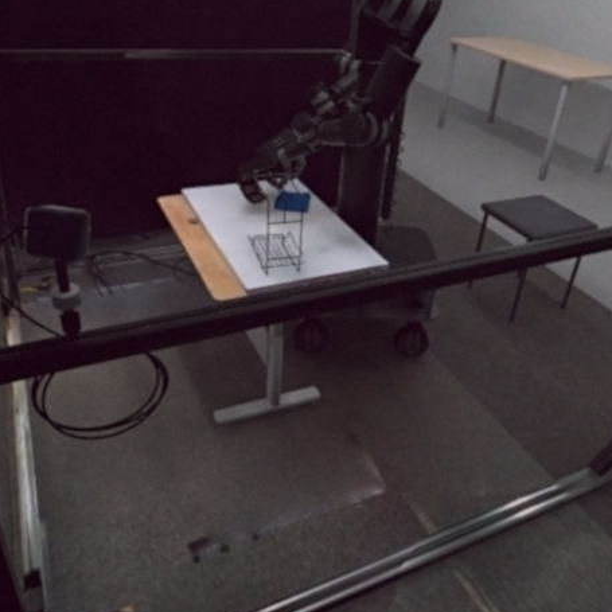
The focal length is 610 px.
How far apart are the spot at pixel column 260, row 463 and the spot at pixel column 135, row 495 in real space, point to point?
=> 42cm
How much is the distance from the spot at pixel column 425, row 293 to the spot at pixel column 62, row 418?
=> 149cm
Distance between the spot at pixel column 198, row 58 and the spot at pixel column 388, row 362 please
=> 161cm
